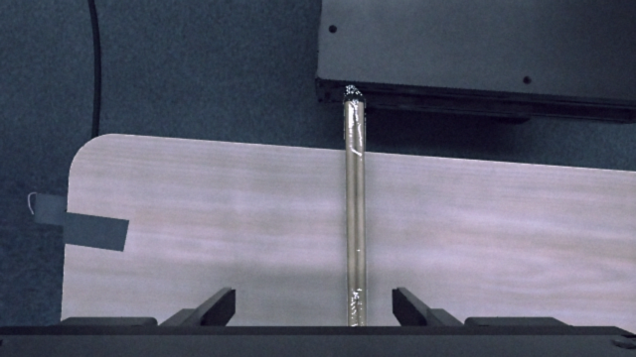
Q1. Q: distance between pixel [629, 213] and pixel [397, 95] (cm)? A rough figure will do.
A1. ~34 cm.

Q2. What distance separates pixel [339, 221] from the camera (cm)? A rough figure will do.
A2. ~19 cm.

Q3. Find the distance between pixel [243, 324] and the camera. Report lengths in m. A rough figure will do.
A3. ~0.19 m.

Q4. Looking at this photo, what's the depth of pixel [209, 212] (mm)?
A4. ~190 mm.

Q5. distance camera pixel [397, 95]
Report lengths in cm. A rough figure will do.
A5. ~48 cm.

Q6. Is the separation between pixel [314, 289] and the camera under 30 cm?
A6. Yes.

